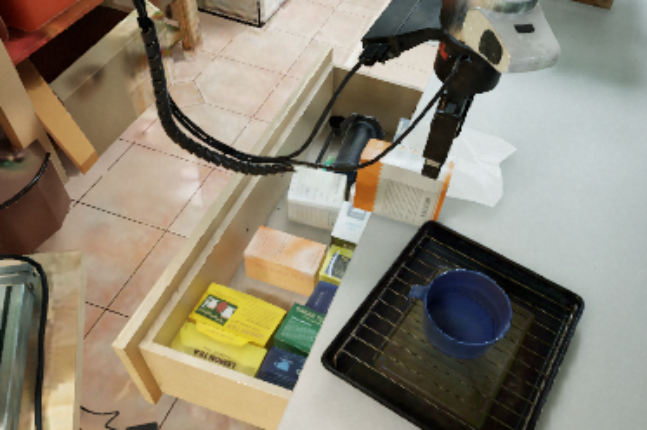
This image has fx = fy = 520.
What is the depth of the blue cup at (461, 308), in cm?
64.7
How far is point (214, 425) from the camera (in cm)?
151.7
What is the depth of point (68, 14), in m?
1.781
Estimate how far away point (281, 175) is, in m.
1.048
